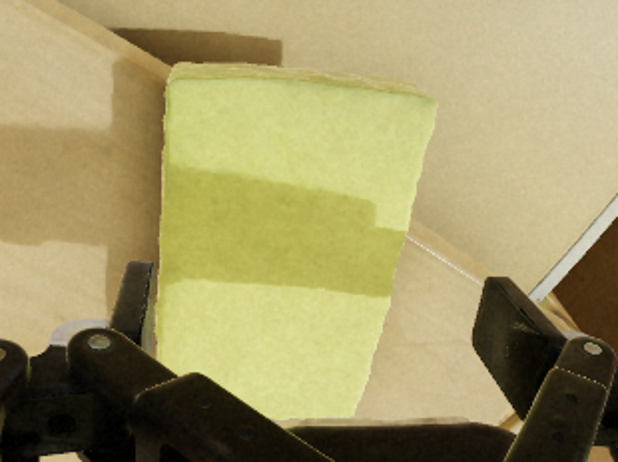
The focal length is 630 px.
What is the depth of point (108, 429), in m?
0.111
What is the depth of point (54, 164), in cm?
18.1
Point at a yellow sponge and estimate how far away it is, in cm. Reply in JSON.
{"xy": [262, 158], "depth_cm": 16.2}
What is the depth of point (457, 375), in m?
0.231
